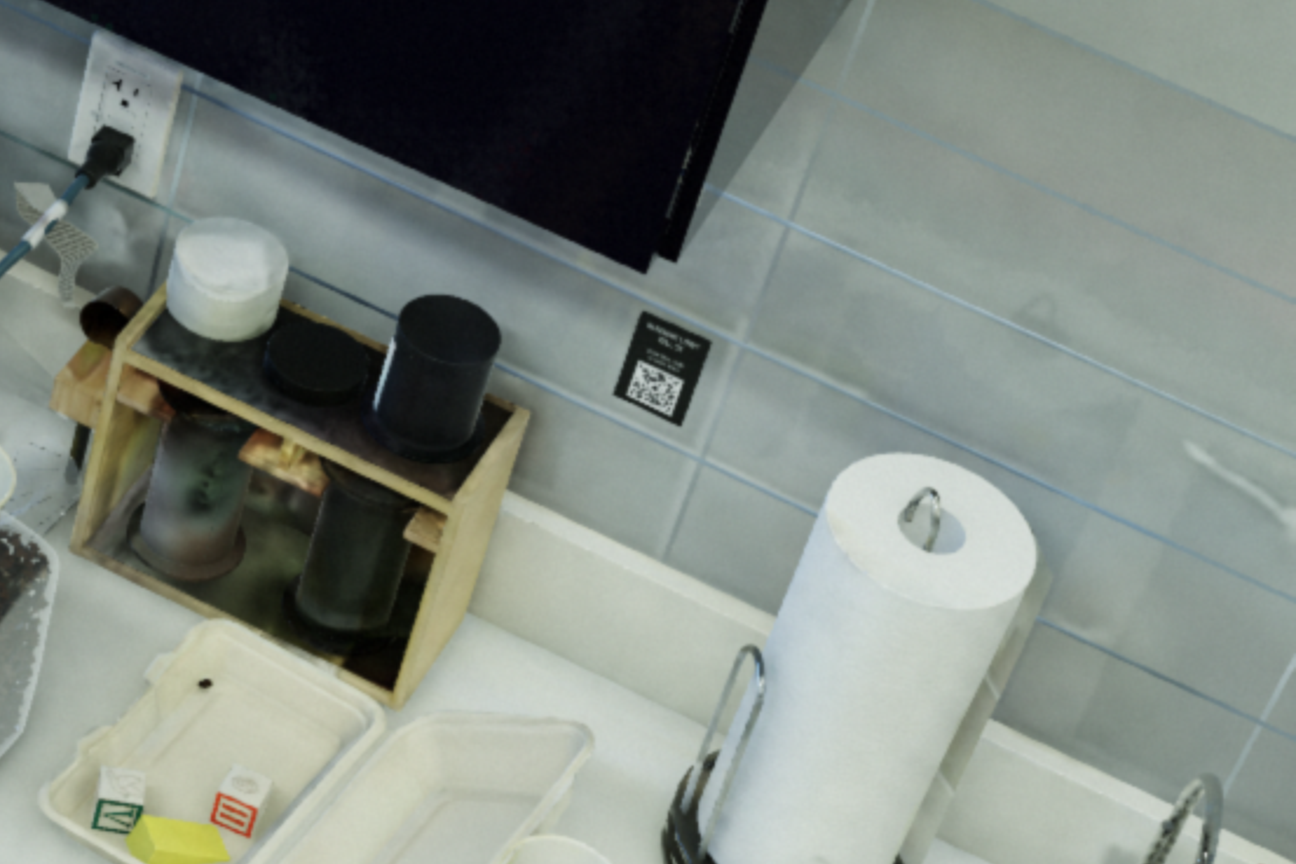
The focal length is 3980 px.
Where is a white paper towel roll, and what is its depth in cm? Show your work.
Position in the image: (922, 628)
Opposite edges: (766, 641), (981, 735)
Apparent size = √((981 − 766)² + (735 − 641)²) = 235 px
Actual size ≈ 15.6 cm
Depth = focal length × actual size ÷ apparent size = 3980 × 15.6 ÷ 235 = 264.2 cm
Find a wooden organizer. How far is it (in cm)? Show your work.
Position in the image: (137, 343)
Opposite edges: (56, 374), (479, 569)
Apparent size = √((479 − 56)² + (569 − 374)²) = 466 px
Actual size ≈ 31.5 cm
Depth = focal length × actual size ÷ apparent size = 3980 × 31.5 ÷ 466 = 269.0 cm
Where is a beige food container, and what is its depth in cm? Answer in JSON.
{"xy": [439, 783], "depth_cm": 266.2}
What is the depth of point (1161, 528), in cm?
254.0
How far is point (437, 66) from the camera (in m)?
2.135
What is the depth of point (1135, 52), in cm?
234.9
